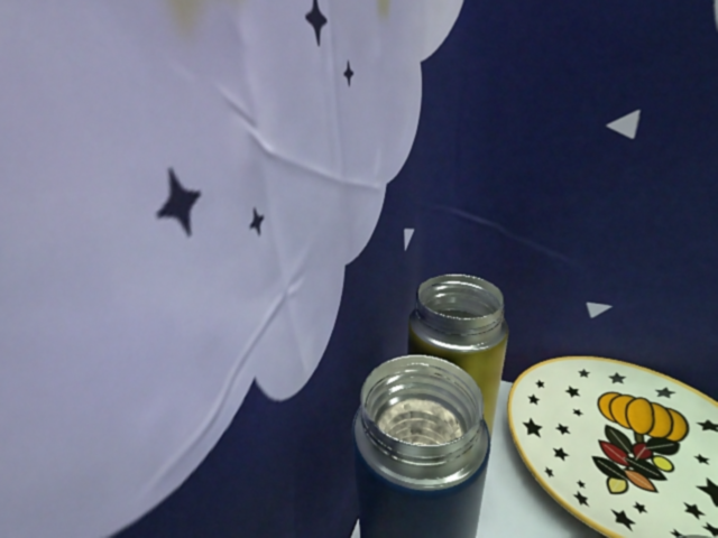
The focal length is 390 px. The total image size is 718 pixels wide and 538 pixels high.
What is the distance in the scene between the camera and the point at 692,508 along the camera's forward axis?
326mm

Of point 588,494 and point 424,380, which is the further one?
point 588,494

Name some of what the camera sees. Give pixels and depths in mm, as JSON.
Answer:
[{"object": "navy thermos", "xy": [413, 494], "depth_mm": 159}]

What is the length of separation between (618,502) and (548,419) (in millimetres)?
91

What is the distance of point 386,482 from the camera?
0.535 feet

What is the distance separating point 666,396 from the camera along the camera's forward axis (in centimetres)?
42.0

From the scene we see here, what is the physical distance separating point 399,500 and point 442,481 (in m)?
0.020

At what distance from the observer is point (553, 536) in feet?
1.041

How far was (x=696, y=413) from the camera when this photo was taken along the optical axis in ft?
1.310

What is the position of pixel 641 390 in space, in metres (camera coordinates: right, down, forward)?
(0.312, 0.135, 0.433)

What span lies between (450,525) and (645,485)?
28.7 cm

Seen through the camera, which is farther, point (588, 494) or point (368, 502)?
point (588, 494)

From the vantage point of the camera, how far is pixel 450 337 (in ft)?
0.770

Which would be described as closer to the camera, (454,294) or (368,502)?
(368,502)

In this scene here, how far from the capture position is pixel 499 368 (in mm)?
249

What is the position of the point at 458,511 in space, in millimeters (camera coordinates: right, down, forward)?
(43, 104, 168)

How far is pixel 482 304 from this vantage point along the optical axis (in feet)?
0.887

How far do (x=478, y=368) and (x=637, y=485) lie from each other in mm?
244
